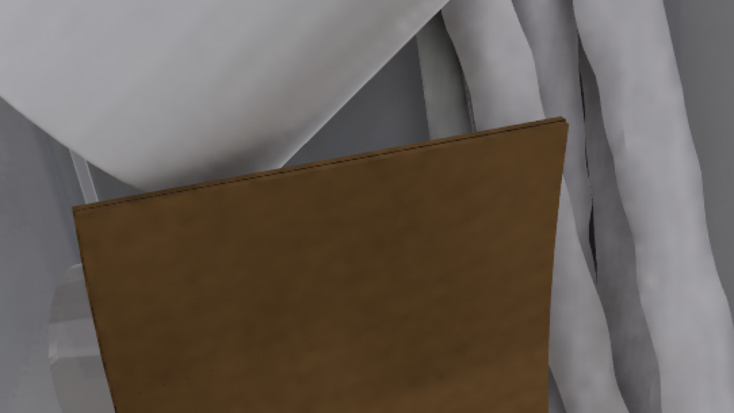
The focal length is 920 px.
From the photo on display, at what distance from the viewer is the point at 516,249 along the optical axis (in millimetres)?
115

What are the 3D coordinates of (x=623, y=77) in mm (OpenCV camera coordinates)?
(34, -17, 132)

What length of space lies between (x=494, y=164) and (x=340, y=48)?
2.3cm

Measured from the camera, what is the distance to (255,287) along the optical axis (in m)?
0.104

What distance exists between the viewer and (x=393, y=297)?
4.41 inches

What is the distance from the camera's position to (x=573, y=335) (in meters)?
0.154

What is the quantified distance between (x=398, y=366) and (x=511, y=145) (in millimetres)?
31

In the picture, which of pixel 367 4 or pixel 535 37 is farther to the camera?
pixel 535 37

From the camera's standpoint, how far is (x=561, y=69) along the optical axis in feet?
0.475

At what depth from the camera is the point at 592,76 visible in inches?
5.78

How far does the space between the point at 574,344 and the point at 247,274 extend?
72 millimetres

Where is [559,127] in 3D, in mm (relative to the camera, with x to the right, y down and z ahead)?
(22, -9, 109)

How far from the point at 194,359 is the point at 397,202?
3.0 centimetres

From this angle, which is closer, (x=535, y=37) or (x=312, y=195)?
(x=312, y=195)

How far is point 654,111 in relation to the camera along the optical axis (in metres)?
0.132

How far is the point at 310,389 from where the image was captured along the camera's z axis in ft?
0.374
